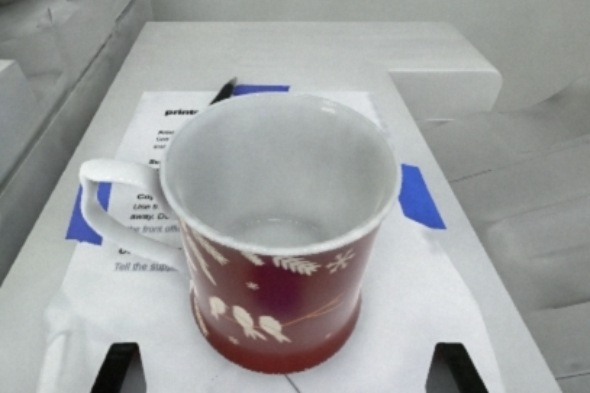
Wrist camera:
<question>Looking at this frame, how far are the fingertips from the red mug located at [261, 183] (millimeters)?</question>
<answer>~98 mm</answer>
